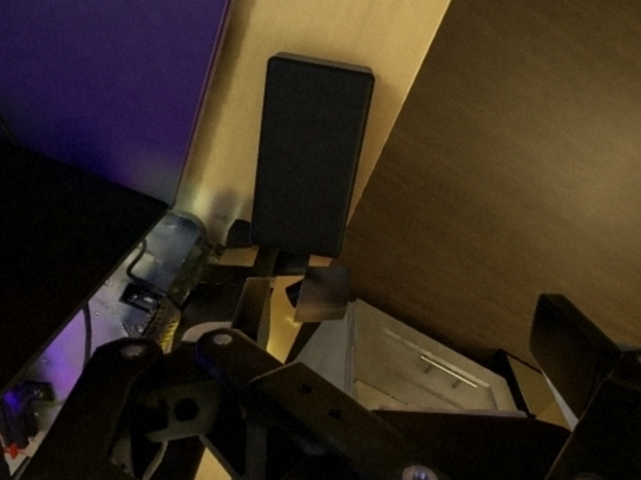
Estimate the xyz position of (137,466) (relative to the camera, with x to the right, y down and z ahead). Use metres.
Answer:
(-0.039, 0.048, 0.104)

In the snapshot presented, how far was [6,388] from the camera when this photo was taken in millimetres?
215

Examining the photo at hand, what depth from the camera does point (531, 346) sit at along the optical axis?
159mm

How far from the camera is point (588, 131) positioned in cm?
109.2

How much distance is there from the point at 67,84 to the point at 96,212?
10.3 centimetres

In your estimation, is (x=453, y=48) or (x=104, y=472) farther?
(x=453, y=48)

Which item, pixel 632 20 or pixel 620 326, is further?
pixel 620 326

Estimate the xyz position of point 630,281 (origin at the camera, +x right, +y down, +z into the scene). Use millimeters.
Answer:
(790, 105, 1239)

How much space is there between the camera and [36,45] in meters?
0.361

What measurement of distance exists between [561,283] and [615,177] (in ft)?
0.963

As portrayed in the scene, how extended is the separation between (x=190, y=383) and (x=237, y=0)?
0.327 metres

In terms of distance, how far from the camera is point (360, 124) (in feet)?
1.131

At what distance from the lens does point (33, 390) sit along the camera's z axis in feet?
1.686

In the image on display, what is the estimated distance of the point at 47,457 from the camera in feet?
0.248

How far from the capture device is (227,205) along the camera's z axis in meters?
0.429

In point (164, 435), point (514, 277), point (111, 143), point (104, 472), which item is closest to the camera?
point (104, 472)

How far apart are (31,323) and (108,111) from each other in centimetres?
19.3
